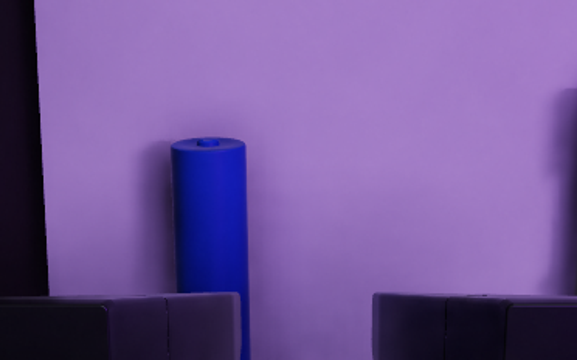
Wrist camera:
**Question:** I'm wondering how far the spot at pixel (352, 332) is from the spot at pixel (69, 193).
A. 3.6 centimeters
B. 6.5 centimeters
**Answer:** B

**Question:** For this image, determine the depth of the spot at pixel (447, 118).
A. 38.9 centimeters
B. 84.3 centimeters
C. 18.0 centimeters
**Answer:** C

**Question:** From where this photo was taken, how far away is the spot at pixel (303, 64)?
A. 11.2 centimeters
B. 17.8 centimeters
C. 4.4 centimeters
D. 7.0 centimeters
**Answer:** B

